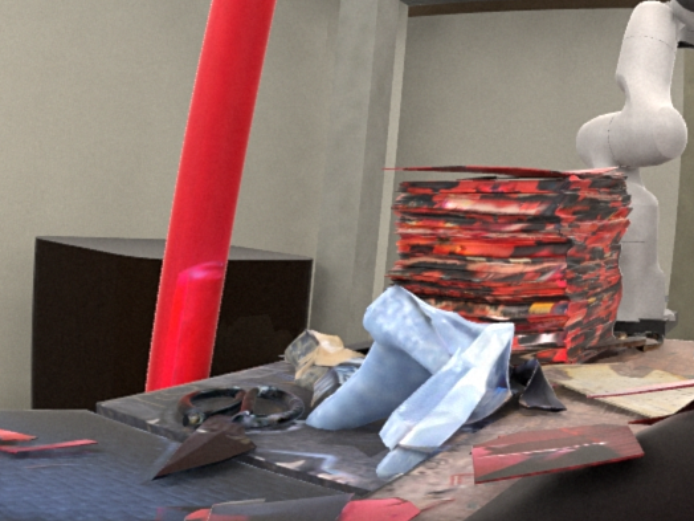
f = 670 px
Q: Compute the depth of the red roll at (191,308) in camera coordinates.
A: around 0.794 m
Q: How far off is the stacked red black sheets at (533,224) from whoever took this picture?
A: around 0.770 m
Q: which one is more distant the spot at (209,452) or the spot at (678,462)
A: the spot at (209,452)
